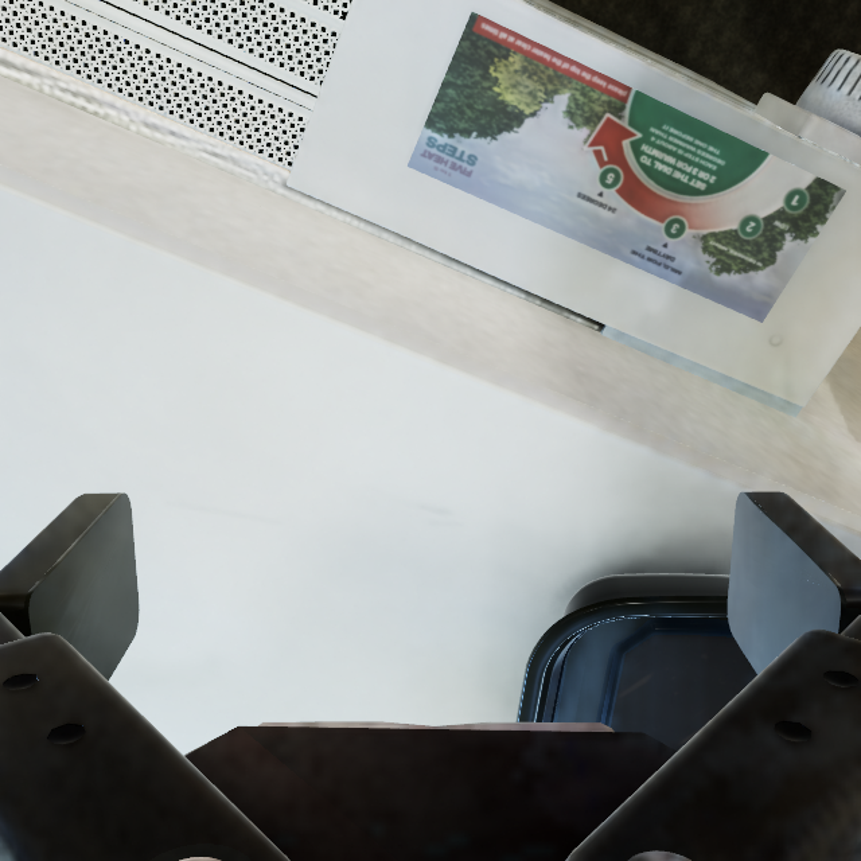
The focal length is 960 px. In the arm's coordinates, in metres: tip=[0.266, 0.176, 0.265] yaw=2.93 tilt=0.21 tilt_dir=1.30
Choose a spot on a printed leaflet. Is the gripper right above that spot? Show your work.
Printed leaflet: at (709, 199)
Spot straight below the gripper: (439, 135)
Offset right in the picture ≈ 0.133 m
Offset up in the picture ≈ -0.031 m
Picture right, in the arm's axes = (cos(yaw), sin(yaw)) = (cos(2.93), sin(2.93)) = (-0.978, 0.210)
Picture up, in the arm's axes = (-sin(yaw), cos(yaw)) = (-0.210, -0.978)
Move = offset right × picture right + offset up × picture up = 0.133 × (-0.978, 0.210) + (-0.031) × (-0.210, -0.978) = (-0.124, 0.058) m
Target = tip + move = (0.266, 0.176) + (-0.124, 0.058) = (0.142, 0.234) m
Distance to move = √((-0.124)² + 0.058²) = 0.137 m
Lined up (within 0.02 m)? 0.137 ≥ 0.02, so no
